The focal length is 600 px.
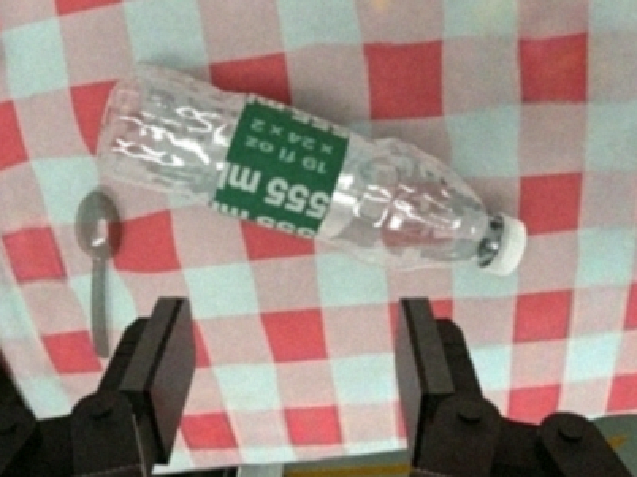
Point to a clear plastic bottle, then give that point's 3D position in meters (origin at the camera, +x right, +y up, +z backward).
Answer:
[244, 176], at (-0.032, 0.027, -0.262)

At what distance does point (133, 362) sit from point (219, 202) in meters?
0.159

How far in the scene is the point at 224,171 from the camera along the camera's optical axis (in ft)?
0.856

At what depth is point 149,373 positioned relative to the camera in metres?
0.116

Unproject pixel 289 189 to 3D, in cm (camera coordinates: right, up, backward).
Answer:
(-1.3, 2.2, -26.5)

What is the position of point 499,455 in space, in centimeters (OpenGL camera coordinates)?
(3.3, -3.9, -10.0)

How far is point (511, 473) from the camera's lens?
99mm

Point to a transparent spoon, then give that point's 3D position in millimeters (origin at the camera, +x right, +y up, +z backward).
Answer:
(89, 209), at (-134, 18, -335)

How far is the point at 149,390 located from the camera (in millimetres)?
111

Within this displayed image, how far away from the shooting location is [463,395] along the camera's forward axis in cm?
10.8

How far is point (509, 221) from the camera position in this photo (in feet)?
0.971

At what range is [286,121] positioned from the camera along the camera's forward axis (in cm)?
26.8

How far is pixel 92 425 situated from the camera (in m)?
0.100

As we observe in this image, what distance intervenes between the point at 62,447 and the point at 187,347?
0.046m
